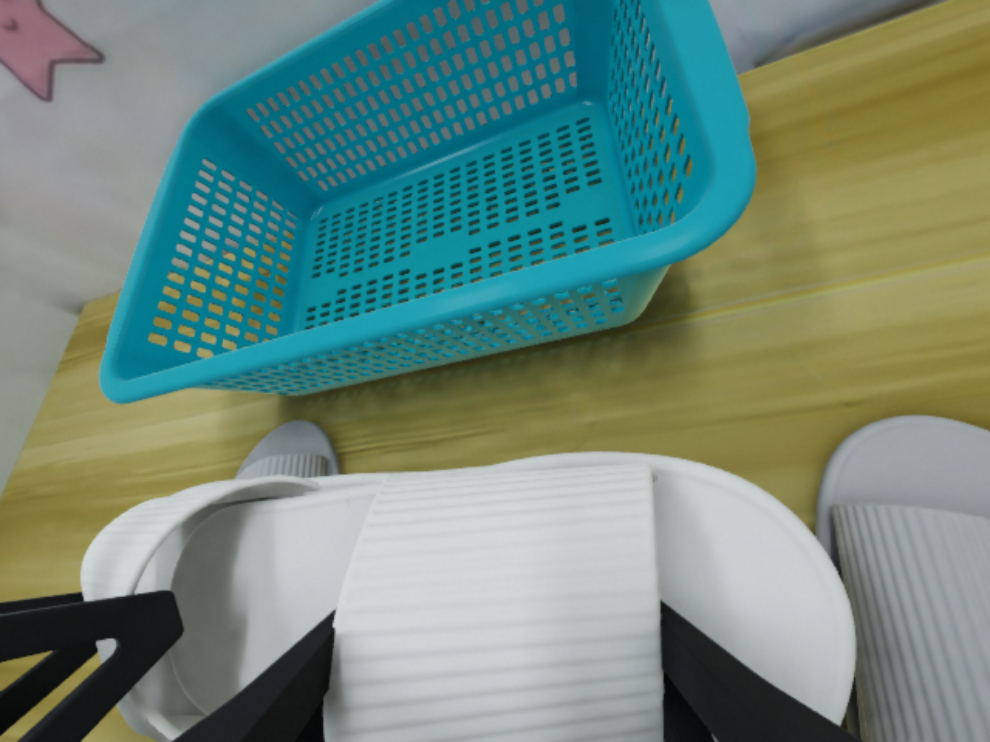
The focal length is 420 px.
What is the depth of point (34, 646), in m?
0.103
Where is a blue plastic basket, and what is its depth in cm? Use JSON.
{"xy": [229, 144], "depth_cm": 33.7}
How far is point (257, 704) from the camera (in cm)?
6.0
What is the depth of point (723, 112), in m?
0.145
